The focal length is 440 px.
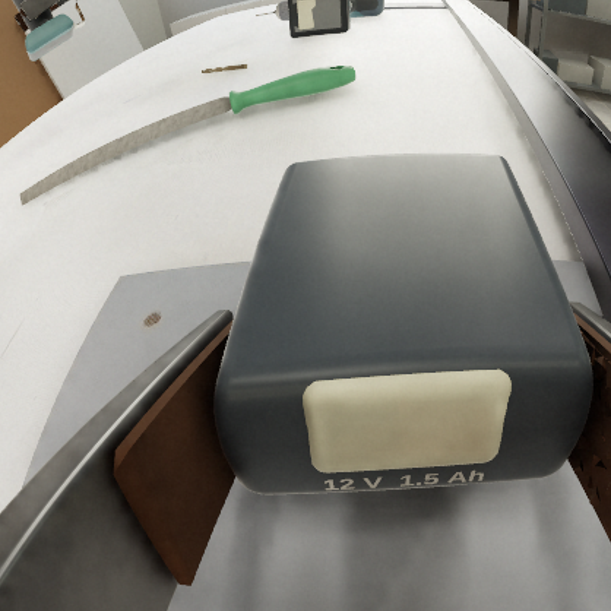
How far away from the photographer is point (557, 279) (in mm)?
66

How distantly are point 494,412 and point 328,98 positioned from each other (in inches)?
12.98

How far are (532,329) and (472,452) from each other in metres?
0.02

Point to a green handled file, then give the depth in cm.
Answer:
(82, 164), 33.7 cm

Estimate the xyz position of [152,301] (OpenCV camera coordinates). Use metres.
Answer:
(-0.061, -0.003, 0.169)

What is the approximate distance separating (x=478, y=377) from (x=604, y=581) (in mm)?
66

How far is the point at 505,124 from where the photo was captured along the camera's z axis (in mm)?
252

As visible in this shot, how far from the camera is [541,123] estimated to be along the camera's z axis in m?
0.20

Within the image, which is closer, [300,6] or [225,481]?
[225,481]

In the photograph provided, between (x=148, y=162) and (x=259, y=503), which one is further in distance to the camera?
(x=148, y=162)

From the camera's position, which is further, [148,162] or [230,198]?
[148,162]

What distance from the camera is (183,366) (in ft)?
0.22

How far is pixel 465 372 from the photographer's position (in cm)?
5.6

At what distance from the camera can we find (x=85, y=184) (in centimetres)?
31.7

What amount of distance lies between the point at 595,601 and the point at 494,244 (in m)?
0.08

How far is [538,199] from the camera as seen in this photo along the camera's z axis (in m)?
0.18

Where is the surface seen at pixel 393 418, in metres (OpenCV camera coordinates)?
(0.012, 0.016, 0.059)

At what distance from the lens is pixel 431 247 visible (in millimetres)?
76
